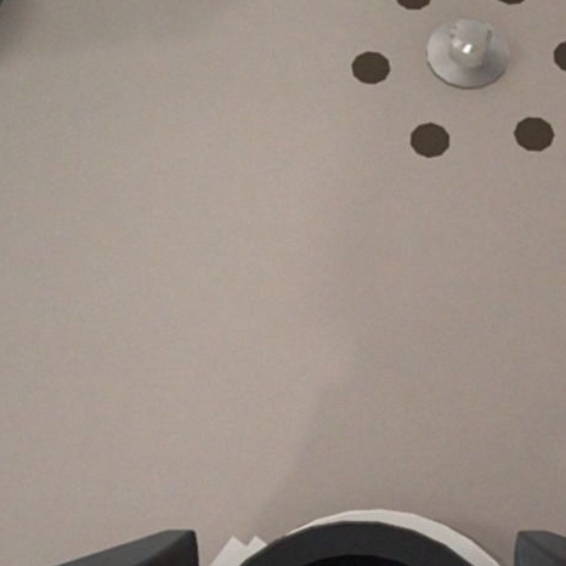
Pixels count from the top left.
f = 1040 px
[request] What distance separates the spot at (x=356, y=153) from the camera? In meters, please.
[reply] 0.193 meters
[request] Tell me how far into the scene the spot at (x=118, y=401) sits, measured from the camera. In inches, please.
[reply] 6.9 inches
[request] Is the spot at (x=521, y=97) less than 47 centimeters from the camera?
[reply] Yes
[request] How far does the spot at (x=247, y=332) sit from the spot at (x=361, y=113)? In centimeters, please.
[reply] 4.9 centimeters
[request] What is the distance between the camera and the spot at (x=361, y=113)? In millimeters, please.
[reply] 197 millimeters
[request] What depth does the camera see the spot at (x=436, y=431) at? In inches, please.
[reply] 6.7 inches
